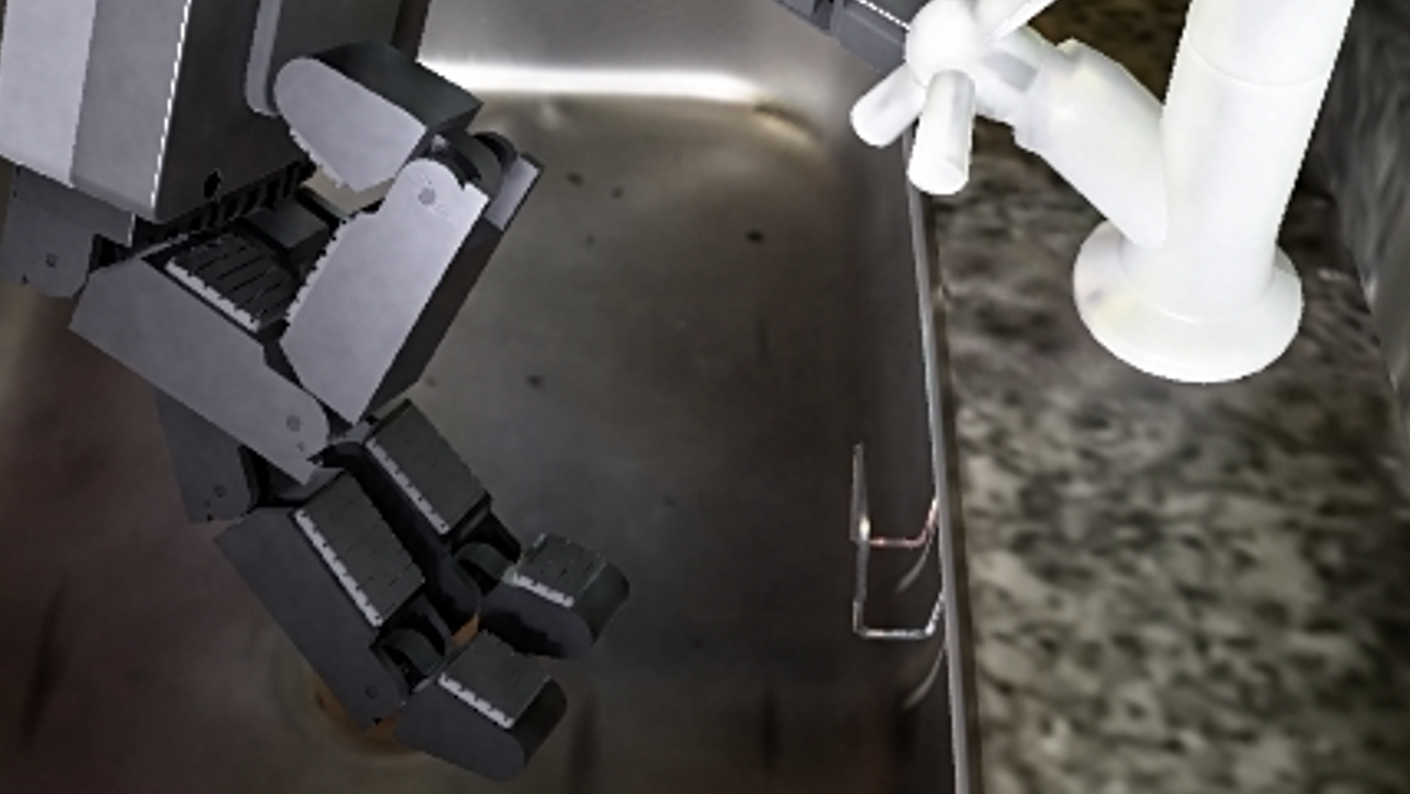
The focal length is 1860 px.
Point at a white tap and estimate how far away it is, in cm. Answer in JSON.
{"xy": [1164, 284], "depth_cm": 38.6}
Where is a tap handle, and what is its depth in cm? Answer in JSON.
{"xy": [960, 51], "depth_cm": 35.6}
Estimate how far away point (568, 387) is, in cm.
57.8
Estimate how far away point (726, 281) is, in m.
0.61
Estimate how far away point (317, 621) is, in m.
0.38
